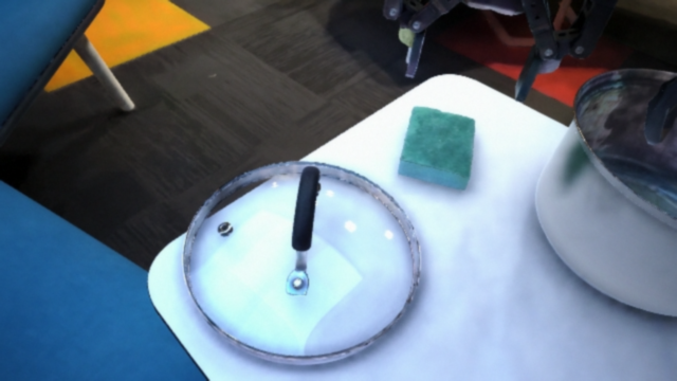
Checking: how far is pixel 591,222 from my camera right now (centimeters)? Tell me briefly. The depth is 30.6 cm.
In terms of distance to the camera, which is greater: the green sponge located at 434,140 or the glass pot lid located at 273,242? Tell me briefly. The green sponge is farther.
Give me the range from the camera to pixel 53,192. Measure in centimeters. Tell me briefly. Roughly 113.8 cm from the viewpoint.
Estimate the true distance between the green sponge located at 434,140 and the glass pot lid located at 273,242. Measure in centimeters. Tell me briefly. Roughly 18.3 cm in a straight line.
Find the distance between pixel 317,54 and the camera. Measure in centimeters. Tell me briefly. Somewhere near 165.7 cm.
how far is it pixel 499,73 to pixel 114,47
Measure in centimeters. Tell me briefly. Just about 136.8 cm.
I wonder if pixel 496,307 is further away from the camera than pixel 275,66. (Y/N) N
